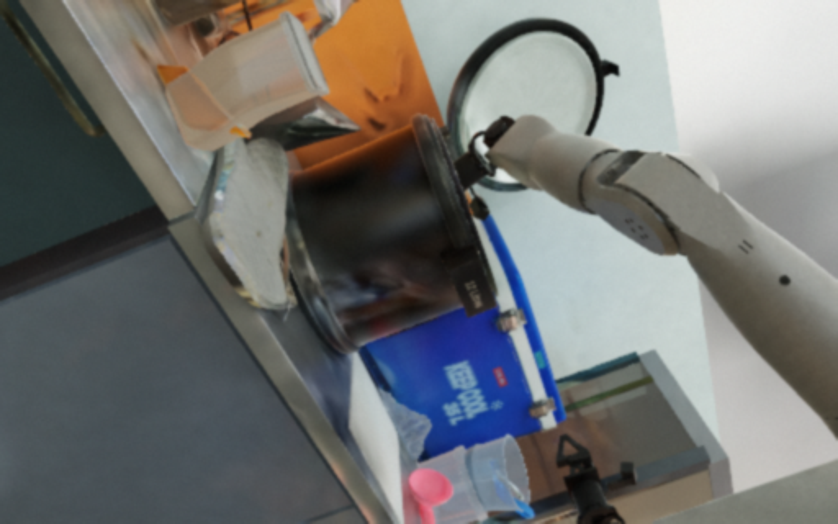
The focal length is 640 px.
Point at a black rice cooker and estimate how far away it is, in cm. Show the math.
Pixel: (403, 248)
Edges: (345, 153), (410, 328)
Apparent size = √((410 - 345)² + (328 - 153)²) = 187 px
Real size ≈ 34.2 cm
Distance from the camera = focal length · real size / apparent size = 640 · 34.2 / 187 = 117.0 cm
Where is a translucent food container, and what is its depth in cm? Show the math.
Pixel: (228, 90)
Edges: (173, 112), (295, 65)
Apparent size = √((295 - 173)² + (112 - 65)²) = 131 px
Real size ≈ 17.0 cm
Distance from the camera = focal length · real size / apparent size = 640 · 17.0 / 131 = 83.1 cm
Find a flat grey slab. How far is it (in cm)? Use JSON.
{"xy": [252, 248], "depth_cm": 85.0}
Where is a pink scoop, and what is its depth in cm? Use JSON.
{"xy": [429, 480], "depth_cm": 143.1}
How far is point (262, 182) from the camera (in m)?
0.969
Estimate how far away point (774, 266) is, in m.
0.674
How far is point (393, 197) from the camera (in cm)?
107.1
